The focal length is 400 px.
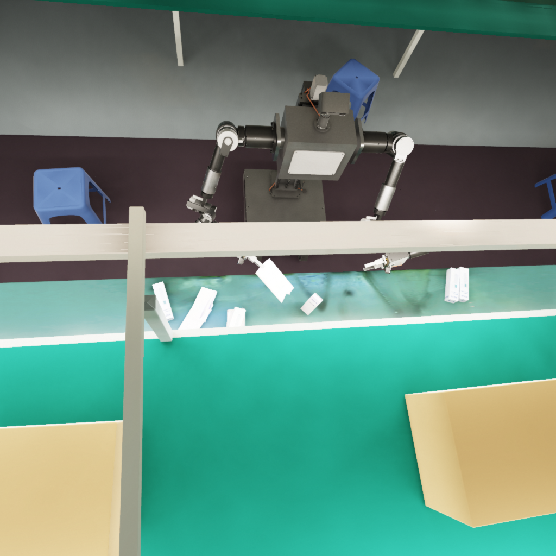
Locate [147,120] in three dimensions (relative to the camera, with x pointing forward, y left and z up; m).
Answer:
(2.986, 0.978, 1.177)

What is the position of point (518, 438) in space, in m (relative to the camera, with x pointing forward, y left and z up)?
(1.184, -0.714, -0.477)

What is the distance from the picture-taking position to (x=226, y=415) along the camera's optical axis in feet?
4.350

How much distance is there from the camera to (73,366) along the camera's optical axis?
51.25 inches

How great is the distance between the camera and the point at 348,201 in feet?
9.935

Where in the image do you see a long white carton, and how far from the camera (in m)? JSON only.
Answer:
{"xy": [455, 280], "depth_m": 2.064}

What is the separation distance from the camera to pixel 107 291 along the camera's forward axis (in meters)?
1.826

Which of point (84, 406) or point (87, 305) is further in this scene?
point (87, 305)

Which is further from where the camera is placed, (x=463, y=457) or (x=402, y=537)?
(x=402, y=537)

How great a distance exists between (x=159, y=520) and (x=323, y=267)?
76.18 inches

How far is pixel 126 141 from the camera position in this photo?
290.2 cm

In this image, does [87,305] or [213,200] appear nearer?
[87,305]

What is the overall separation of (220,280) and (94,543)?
1143 millimetres

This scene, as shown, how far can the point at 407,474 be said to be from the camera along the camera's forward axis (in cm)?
135.5

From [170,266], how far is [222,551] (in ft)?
5.909

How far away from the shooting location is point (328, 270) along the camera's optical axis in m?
2.828

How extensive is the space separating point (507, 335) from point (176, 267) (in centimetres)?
194.6

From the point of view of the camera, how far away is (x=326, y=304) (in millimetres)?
1967

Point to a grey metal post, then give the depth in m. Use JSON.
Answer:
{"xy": [160, 327], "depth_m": 1.130}
